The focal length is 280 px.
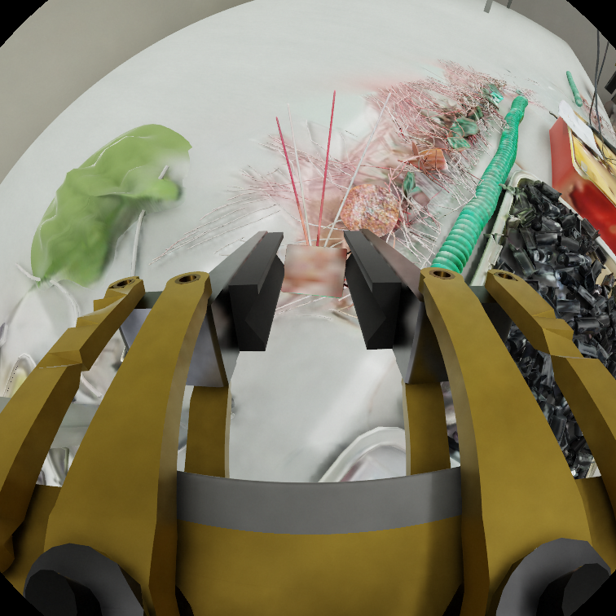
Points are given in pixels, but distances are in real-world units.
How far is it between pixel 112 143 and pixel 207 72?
220 millimetres

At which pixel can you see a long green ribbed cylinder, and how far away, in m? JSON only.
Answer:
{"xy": [470, 226], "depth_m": 0.217}

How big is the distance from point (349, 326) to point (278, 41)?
598 mm

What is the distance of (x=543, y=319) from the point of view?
3.6 centimetres

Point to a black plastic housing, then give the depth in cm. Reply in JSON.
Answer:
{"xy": [594, 323], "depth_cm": 15.4}

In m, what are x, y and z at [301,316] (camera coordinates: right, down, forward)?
(-0.006, 0.007, 0.226)

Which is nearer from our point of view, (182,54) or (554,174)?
(554,174)

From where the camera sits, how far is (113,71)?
1.410ft

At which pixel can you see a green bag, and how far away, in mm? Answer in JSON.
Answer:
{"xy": [96, 226], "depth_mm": 229}

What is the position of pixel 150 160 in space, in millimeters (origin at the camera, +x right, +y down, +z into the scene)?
(-187, -175, 262)

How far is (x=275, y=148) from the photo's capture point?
0.280m

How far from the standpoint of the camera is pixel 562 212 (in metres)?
0.224

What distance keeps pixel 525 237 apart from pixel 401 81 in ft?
1.051

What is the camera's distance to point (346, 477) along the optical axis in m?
0.185

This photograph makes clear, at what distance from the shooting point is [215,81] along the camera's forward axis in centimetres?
34.0

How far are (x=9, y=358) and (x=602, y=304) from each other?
0.722 meters

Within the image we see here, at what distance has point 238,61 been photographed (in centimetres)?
36.0

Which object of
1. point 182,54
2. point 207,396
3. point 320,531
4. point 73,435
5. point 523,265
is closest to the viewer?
point 320,531

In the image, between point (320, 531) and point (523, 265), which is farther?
point (523, 265)

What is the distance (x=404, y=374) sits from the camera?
64 millimetres

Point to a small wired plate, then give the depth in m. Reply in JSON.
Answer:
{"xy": [309, 278], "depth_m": 0.129}
